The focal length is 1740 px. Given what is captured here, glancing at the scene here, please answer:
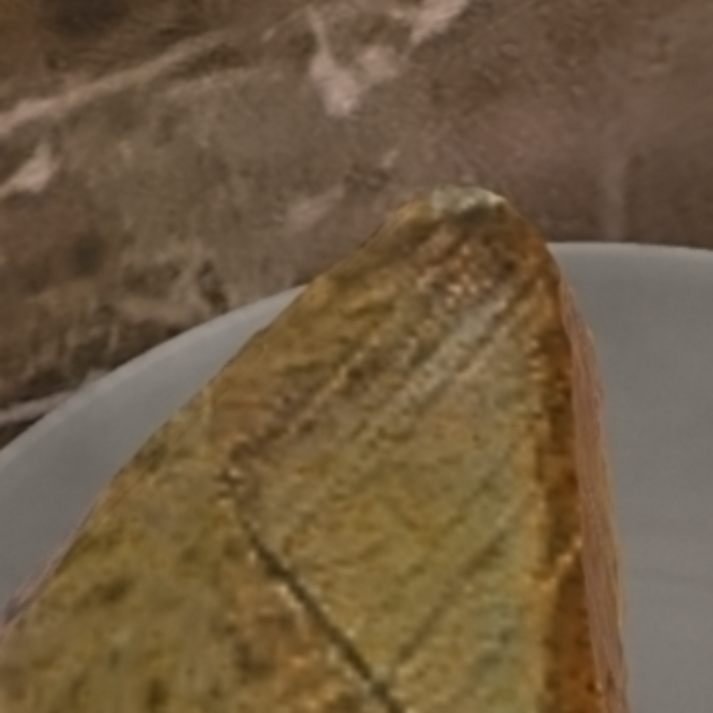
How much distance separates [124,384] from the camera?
257mm

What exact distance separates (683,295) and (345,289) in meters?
0.11

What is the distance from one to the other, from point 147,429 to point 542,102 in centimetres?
11.9

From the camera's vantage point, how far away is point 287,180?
12.82 inches

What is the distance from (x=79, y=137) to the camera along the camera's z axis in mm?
328

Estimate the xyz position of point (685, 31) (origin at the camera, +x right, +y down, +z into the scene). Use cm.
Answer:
(6.6, -6.5, 35.1)

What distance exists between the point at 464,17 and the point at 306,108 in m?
0.04

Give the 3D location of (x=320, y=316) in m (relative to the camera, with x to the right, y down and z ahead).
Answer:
(-0.004, -0.004, 0.184)

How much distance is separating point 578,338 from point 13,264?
0.481 feet

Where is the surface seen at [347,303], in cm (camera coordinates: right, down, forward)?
(-0.1, -0.6, 18.5)

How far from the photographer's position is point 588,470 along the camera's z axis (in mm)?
185

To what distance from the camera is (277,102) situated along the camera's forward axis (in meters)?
0.34

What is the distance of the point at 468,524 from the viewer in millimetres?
172

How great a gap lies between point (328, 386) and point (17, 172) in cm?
16.0

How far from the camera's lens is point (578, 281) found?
0.907ft

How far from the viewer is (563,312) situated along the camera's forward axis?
18.9cm

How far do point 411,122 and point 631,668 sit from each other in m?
0.12

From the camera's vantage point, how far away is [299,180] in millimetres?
326
